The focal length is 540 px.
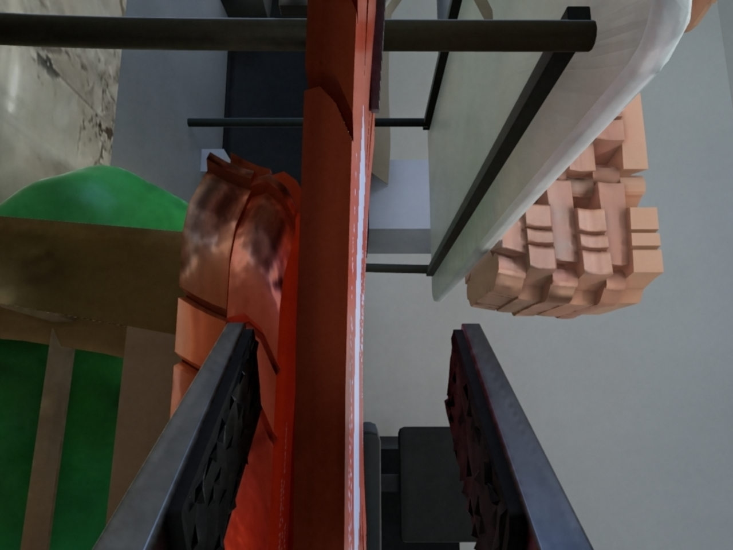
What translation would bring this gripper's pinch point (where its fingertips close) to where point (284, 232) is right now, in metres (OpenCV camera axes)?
(-0.031, -0.039, 0.100)

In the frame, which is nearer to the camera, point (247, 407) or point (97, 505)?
point (247, 407)

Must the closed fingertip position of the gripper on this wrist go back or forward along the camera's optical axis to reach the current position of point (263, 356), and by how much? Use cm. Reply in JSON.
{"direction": "forward", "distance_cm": 7.4}

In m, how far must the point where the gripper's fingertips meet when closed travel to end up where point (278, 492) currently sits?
0.105

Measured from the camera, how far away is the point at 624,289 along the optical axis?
3.098ft

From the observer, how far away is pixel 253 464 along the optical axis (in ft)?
0.623

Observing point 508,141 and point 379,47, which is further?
point 508,141

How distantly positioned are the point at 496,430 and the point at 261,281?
5.17 inches

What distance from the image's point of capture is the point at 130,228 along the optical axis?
29.3 cm

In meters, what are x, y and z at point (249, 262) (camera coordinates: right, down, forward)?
(-0.044, -0.005, 0.203)

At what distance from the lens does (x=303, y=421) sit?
100 mm

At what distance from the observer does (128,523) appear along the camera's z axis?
0.229 feet

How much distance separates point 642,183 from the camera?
937mm

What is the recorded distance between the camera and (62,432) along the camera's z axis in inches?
20.00

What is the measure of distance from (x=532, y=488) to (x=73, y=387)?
23.59 inches

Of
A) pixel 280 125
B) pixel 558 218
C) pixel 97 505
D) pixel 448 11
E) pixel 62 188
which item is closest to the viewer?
pixel 97 505

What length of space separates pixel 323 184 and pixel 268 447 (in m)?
0.121

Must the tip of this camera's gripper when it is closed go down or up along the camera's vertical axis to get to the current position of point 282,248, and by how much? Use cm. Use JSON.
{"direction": "up", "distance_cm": 3.2}

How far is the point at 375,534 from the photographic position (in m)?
1.622

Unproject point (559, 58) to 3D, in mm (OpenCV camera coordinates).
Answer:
(177, -198, 494)

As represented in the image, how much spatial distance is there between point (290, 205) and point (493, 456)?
17.0cm

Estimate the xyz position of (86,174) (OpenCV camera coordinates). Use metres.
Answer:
(-0.357, -0.128, 0.688)

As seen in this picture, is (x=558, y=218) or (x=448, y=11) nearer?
(x=558, y=218)

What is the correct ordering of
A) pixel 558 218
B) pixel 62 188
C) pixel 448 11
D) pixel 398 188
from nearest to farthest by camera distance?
pixel 62 188 → pixel 558 218 → pixel 448 11 → pixel 398 188

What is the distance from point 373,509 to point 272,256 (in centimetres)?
159.8

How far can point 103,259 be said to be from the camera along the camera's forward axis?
0.936ft

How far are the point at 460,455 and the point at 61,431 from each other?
0.515 metres
